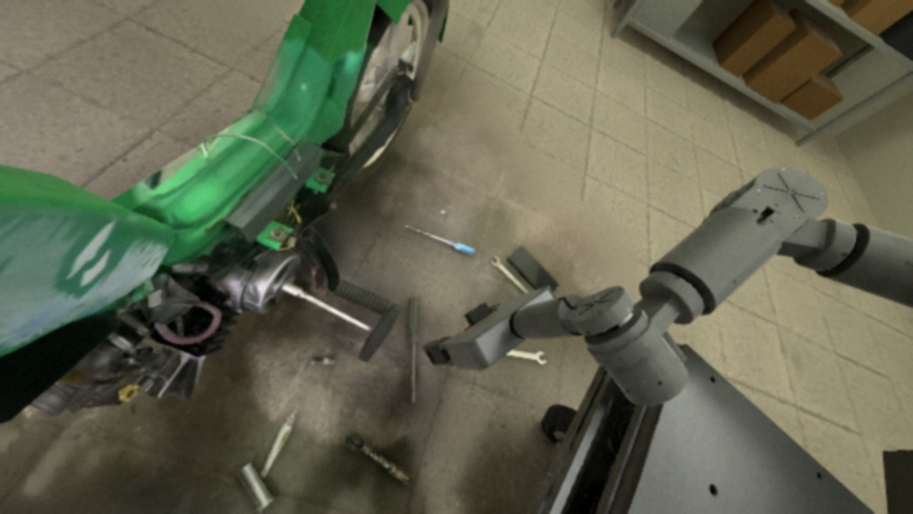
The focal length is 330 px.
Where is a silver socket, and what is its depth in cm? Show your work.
Position in the image: (251, 487)
Opposite edges: (244, 466), (267, 506)
Span in the image = √((267 - 244)² + (506 - 466)²) = 46 px
Physical span ≈ 7.6 cm
Distance from the camera = focal length · physical span / span in the image = 330 · 7.6 / 46 = 54.5 cm
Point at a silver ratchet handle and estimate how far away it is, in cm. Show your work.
Position in the image: (357, 441)
Opposite edges: (346, 434), (408, 483)
Span in the image = √((408 - 346)² + (483 - 434)²) = 79 px
Physical span ≈ 15.4 cm
Distance from the camera = focal length · physical span / span in the image = 330 · 15.4 / 79 = 64.3 cm
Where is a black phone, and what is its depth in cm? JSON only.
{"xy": [525, 259], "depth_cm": 98.9}
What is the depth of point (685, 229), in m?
1.331
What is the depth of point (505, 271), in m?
0.950
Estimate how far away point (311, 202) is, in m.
0.517
